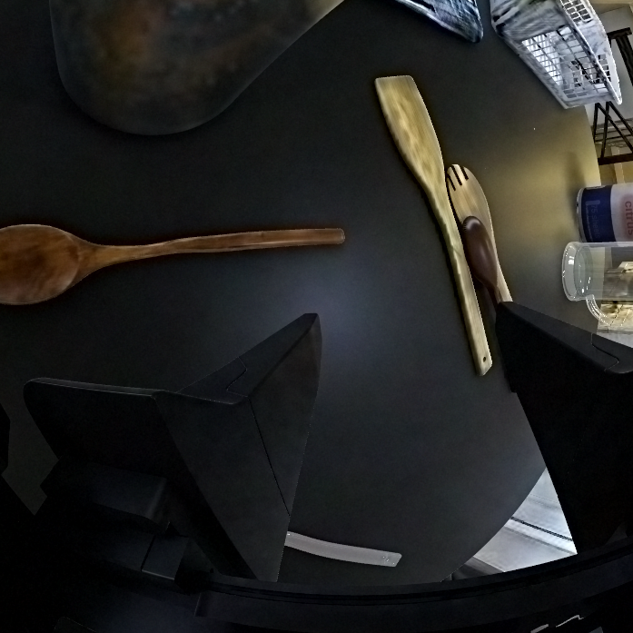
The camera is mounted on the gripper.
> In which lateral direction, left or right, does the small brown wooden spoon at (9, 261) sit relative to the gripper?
left
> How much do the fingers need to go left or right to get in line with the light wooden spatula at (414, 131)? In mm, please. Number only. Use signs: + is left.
-27
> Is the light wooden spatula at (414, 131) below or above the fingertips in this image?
above
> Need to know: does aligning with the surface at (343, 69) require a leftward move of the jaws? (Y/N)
Y
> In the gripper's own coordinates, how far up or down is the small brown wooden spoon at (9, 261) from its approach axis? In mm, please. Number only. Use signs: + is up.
13
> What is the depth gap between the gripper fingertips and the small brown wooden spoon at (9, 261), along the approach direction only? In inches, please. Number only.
0.9
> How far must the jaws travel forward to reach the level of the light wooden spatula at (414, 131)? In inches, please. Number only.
9.2
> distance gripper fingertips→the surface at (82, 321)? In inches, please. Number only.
6.7
